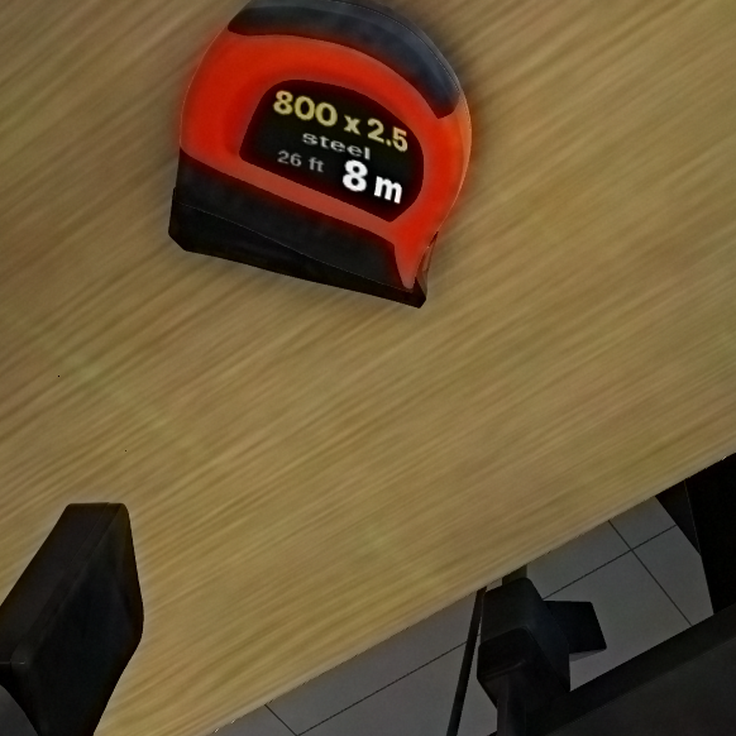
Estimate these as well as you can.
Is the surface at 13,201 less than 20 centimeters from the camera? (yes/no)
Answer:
no
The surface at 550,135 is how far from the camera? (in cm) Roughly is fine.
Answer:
approx. 37 centimeters
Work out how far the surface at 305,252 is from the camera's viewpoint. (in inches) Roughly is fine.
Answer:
approx. 14 inches
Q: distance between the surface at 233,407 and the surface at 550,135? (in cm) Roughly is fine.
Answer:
approx. 14 centimeters
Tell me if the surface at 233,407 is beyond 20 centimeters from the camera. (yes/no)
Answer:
yes
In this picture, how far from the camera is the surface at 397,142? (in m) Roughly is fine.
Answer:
approx. 0.33 meters
